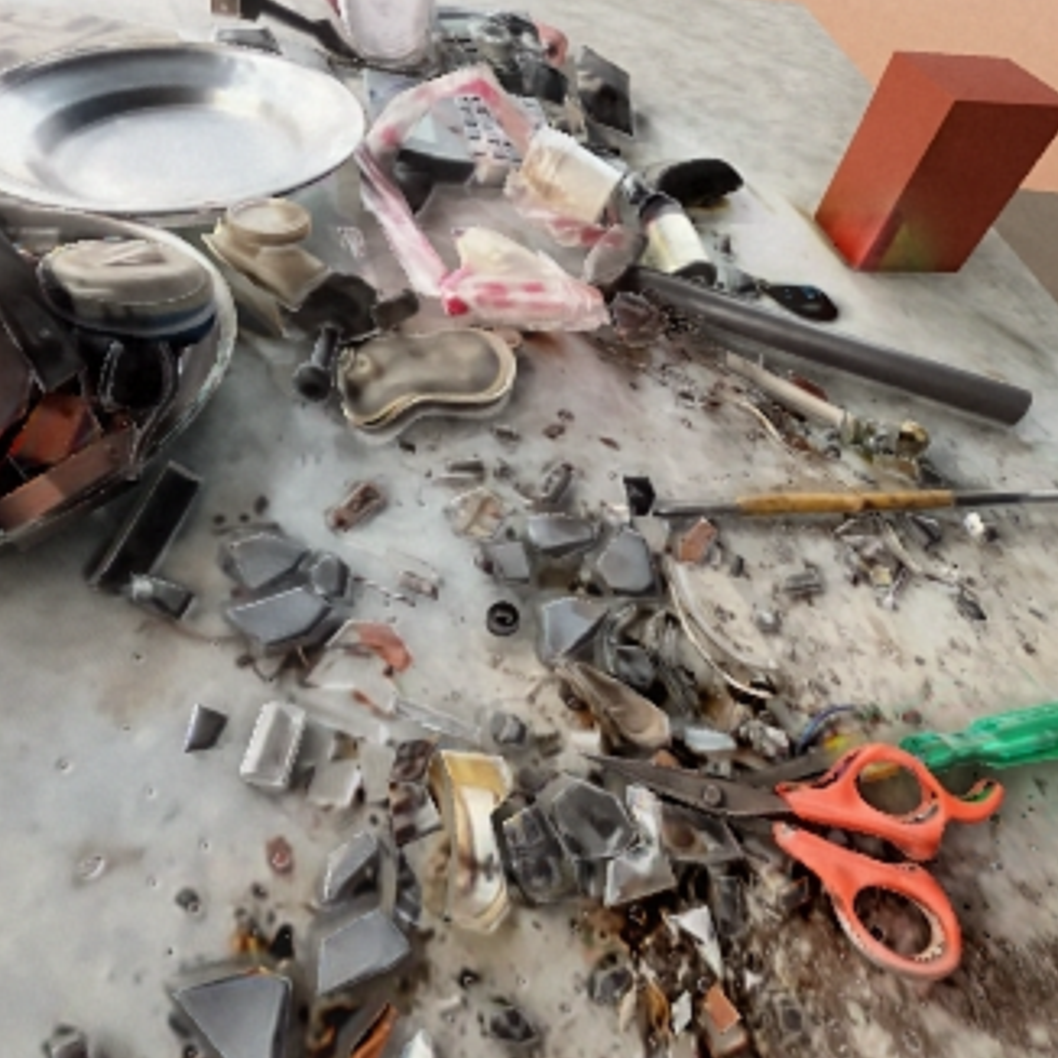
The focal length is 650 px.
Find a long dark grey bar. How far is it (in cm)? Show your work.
Location: (618, 258)
Opposite edges: (587, 253), (1015, 424)
Size in the image = sqrt((1015 - 587)^2 + (424 - 253)^2) = 461 px
True size: about 25.2 cm
Distance from the camera = focal length * true size / size in the image = 650 * 25.2 / 461 = 35.5 cm
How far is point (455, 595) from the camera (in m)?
0.266
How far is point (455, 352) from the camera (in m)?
0.343
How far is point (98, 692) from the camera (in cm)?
22.9
